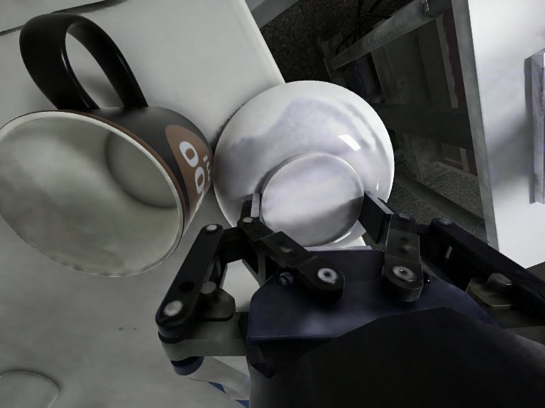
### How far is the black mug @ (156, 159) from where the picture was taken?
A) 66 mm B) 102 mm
B

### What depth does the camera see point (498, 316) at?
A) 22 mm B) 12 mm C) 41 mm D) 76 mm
D

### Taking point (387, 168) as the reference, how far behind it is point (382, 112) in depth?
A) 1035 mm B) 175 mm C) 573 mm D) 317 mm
C

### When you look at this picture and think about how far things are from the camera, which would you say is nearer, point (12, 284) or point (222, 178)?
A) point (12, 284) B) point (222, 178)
B

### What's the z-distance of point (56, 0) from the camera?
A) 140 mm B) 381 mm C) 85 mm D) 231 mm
A

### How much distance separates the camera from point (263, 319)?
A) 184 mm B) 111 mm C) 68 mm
C

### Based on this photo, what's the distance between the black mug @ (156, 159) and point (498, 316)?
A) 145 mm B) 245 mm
A

